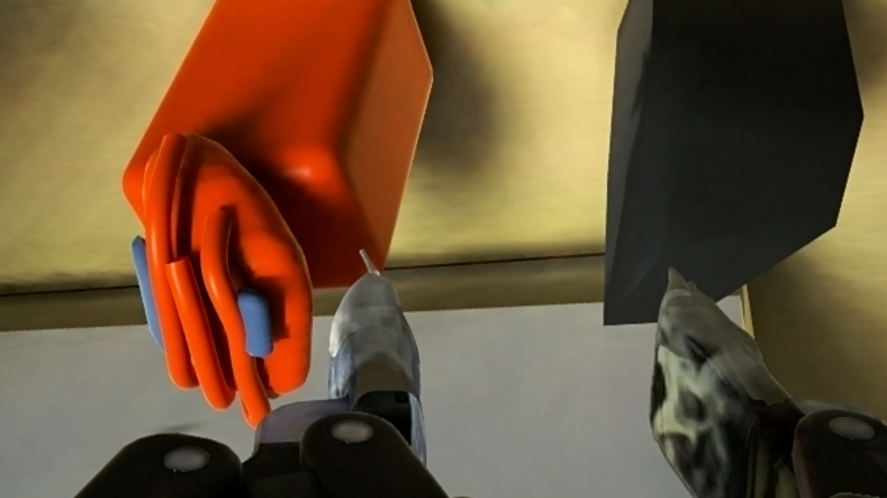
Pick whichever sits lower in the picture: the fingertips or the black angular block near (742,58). In the picture, the fingertips appear lower than the black angular block near (742,58).
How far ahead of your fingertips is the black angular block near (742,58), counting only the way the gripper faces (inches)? 4.9in from the fingertips.
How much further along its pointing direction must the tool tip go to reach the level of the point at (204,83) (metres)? 0.168m along the approach axis.
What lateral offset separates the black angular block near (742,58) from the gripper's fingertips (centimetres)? It's 8.4cm to the right.
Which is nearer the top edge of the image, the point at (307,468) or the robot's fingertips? The robot's fingertips are nearer the top of the image than the point at (307,468).
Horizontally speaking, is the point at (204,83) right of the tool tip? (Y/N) N
